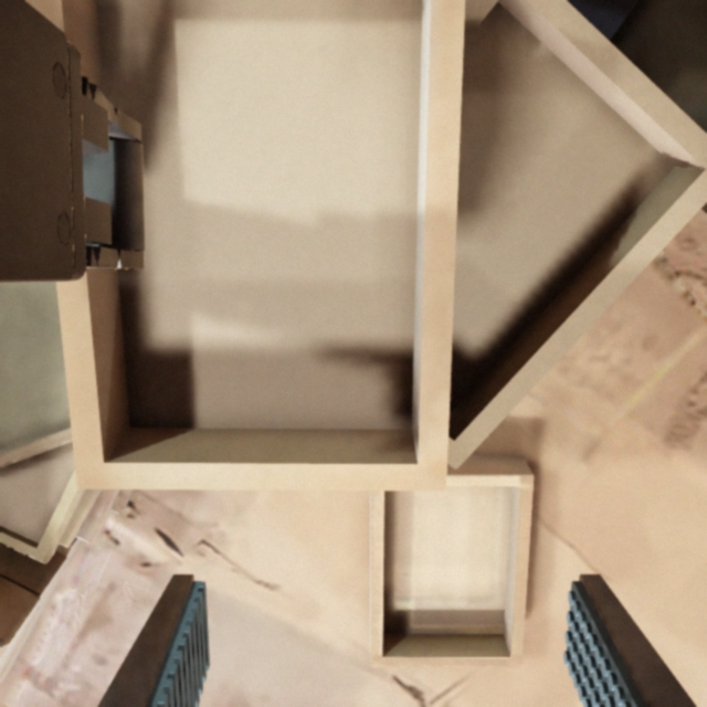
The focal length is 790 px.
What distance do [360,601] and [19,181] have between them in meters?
0.64

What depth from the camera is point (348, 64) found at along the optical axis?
0.27 m

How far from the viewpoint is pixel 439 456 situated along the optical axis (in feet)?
0.90

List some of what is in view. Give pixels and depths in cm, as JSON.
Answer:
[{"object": "open tray", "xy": [468, 549], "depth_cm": 67.8}]

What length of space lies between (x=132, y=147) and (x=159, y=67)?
0.10 m

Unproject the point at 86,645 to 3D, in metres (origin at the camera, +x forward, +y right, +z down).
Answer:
(0.713, -0.241, 0.264)

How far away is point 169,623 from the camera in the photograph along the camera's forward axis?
6.38 inches

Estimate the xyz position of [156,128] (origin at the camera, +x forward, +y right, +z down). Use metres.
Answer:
(0.276, -0.069, -0.078)

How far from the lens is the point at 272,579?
2.278ft

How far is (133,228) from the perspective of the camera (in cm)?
19.1

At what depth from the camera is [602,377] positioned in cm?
64.4

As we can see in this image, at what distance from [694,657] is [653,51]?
39.14 inches

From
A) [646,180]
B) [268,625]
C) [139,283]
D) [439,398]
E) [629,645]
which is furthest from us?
[268,625]

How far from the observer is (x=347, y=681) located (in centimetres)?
72.1

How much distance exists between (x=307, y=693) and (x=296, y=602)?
0.10m

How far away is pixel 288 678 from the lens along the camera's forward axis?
0.72 metres

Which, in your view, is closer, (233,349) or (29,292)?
(233,349)

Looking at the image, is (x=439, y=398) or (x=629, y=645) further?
(x=439, y=398)
